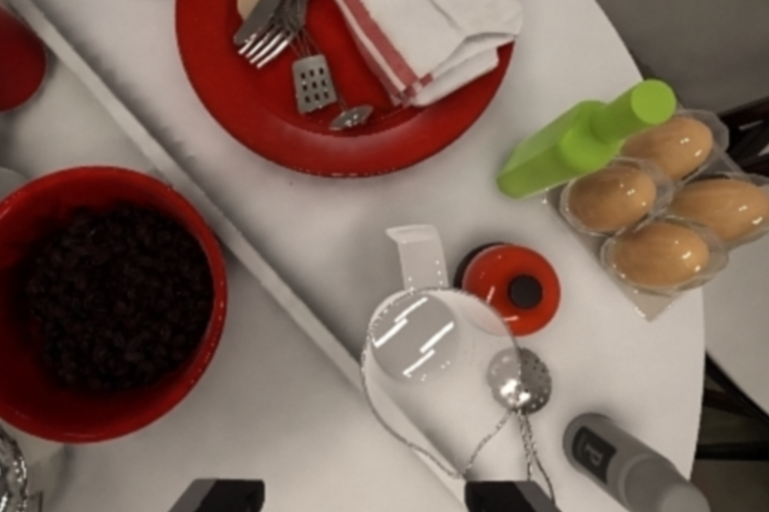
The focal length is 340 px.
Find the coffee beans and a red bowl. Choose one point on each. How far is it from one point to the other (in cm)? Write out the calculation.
Coffee beans: at (192, 288), depth ~ 22.5 cm
Red bowl: at (6, 344), depth ~ 21.4 cm
Difference across the image ~ 11.7 cm
Depth difference = 22.5 - 21.4 = 1.1 cm
Total distance = sqrt(difference across the image**2 + depth difference**2) = sqrt(11.7**2 + 1.1**2) = 11.8 cm
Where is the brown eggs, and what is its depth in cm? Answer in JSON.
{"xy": [658, 185], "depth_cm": 19.5}
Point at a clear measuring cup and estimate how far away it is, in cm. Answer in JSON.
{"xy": [444, 364], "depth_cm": 25.3}
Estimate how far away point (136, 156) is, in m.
0.263
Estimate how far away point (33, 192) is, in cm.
20.7
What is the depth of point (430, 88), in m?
0.247
